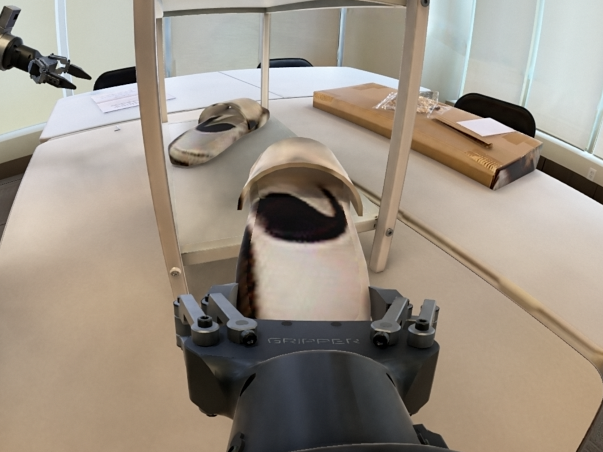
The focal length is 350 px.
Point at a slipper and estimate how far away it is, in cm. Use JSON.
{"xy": [313, 193], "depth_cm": 31.5}
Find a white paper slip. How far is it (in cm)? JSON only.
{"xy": [488, 126], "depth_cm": 84.8}
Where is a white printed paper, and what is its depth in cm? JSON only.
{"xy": [129, 98], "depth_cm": 126.1}
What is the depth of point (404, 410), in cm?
7.1
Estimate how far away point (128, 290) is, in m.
0.374
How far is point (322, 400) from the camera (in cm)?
6.4
